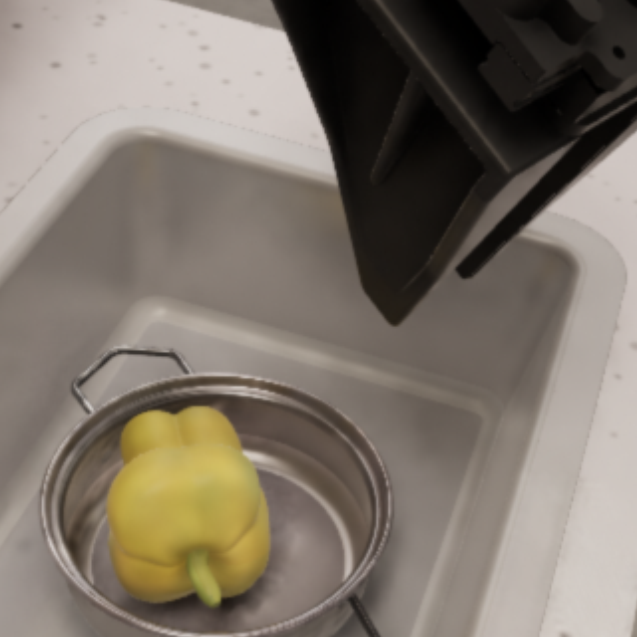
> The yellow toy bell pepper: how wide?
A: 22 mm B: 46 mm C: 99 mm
B: 46 mm
